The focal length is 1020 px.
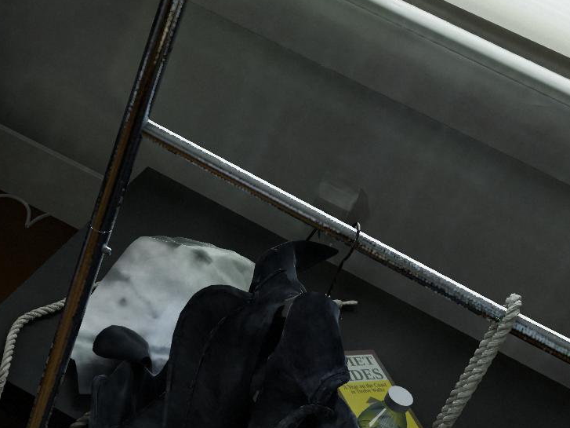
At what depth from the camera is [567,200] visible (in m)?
1.908

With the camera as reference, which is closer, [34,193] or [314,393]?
[314,393]

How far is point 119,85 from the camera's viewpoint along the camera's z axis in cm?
208.1

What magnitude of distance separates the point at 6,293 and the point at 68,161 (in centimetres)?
33.0

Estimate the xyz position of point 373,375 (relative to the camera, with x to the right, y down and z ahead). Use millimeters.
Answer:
(125, 227, 1438)

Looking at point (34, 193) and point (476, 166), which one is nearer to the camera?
point (476, 166)

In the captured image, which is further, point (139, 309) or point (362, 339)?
point (362, 339)

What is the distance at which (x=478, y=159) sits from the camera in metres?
1.923

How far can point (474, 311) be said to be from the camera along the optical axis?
36.64 inches

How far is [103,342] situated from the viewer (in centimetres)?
122.2

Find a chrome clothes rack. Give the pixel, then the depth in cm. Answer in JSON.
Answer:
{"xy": [151, 61], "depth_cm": 92.7}

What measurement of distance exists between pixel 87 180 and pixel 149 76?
128.7cm

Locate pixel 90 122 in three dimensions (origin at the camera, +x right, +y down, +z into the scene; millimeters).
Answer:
(-408, -192, 2140)

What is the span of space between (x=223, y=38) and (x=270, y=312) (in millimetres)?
1021

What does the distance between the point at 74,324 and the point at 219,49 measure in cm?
99.4

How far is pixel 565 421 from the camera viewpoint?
1547 mm

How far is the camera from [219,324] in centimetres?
108.8

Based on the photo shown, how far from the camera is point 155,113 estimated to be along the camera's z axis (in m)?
2.084
